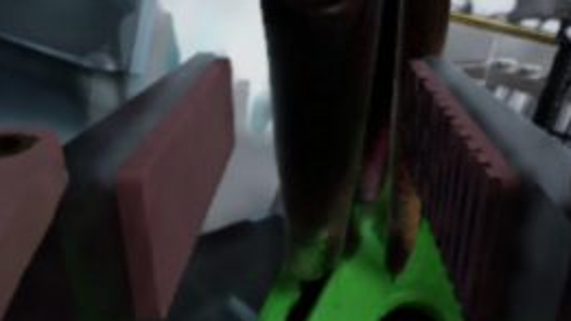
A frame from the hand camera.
How far must the end effector travel sideways and vertically to aim directly at pixel 379,308? Give it in mm. -> right: 22 millimetres, down: 88 millimetres
How far does the arm still need to advance before the fingertips are even with pixel 379,308? Give it in mm. -> 44 millimetres
how much do we shift the wrist sideways to center the fingers on pixel 171,64
Give it in mm. -> left: 123 millimetres
How far does the TCP still need to travel forward to reach the level of pixel 171,64? Give it in mm. -> 324 millimetres
